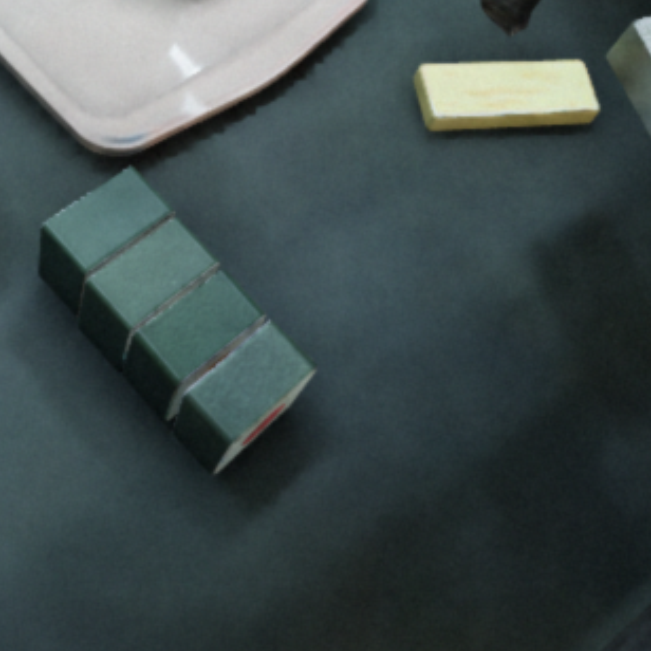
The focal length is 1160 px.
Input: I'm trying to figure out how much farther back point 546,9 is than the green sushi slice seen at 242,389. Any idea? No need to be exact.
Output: 14 cm.
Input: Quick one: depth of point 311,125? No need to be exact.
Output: 44 cm.
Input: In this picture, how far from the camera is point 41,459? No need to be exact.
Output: 37 cm.
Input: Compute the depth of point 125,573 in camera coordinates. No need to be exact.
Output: 37 cm.
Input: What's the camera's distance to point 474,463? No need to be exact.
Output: 41 cm.
